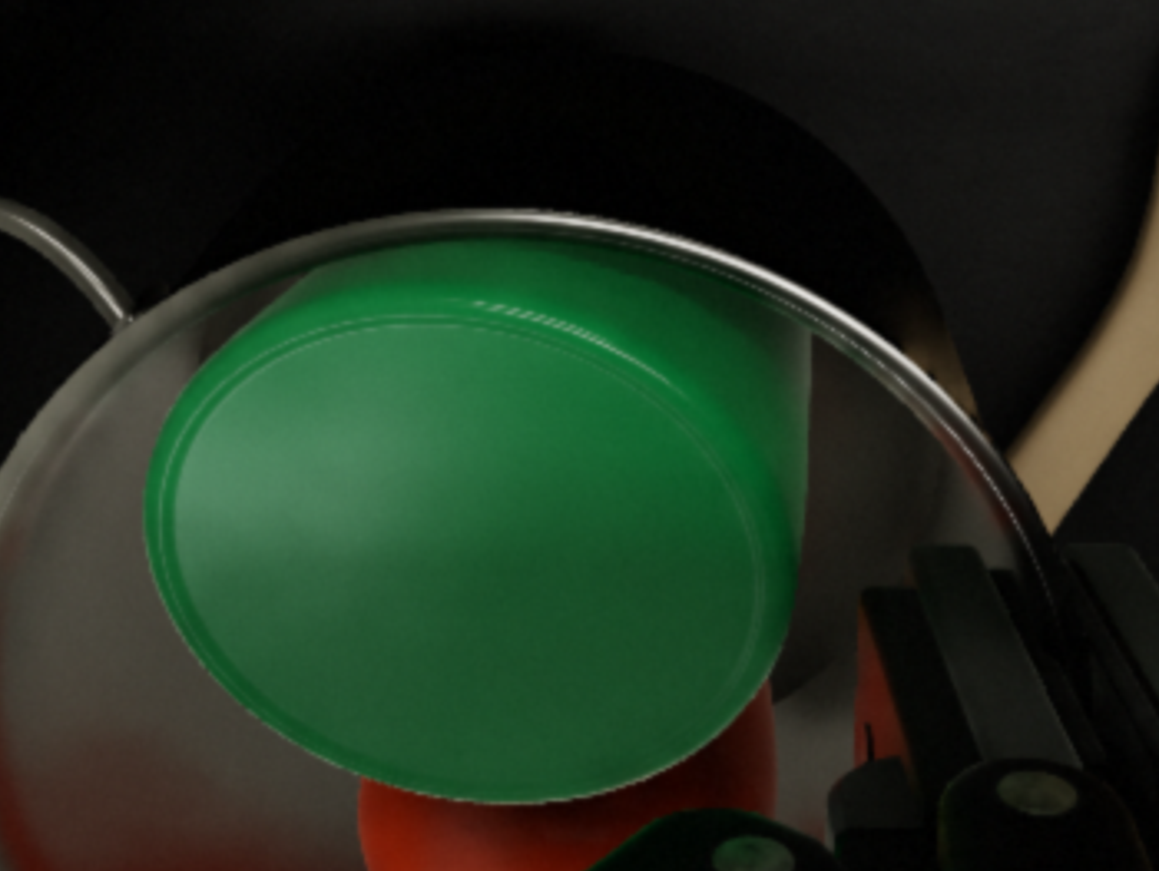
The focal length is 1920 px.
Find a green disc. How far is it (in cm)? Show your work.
Pixel: (452, 531)
Opposite edges: (145, 489), (800, 548)
Size in the image = √((800 - 145)² + (548 - 489)²) = 658 px
Physical size ≈ 4.9 cm
Depth = focal length × physical size / size in the image = 1920 × 4.9 / 658 = 14.3 cm
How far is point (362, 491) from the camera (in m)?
0.141
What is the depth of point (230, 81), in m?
0.228
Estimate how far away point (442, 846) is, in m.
0.162
